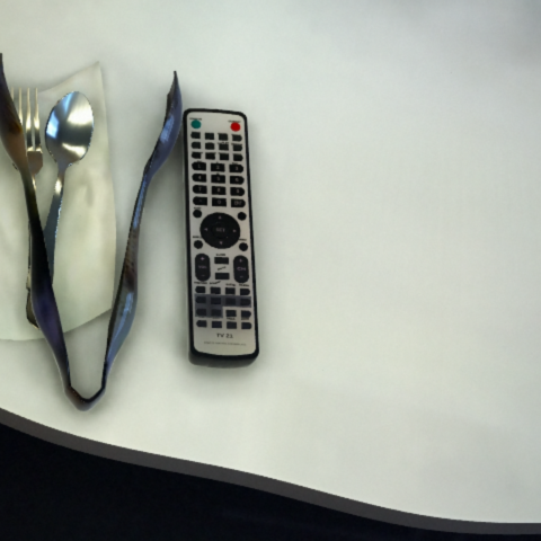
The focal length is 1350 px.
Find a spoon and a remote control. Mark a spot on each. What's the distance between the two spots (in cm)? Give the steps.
Spoon: pixel (72, 125), depth ≈ 101.5 cm
Remote control: pixel (225, 153), depth ≈ 100.4 cm
Gap across the image ≈ 11.7 cm
Depth gap = 101.5 - 100.4 = 1.1 cm
Distance = sqrt(gap across the image^2 + depth gap^2) = sqrt(11.7^2 + 1.1^2) = 11.8 cm
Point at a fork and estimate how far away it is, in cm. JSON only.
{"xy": [35, 154], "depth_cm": 100.2}
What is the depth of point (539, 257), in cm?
102.9
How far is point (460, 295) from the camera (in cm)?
100.4
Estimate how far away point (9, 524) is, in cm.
164.1
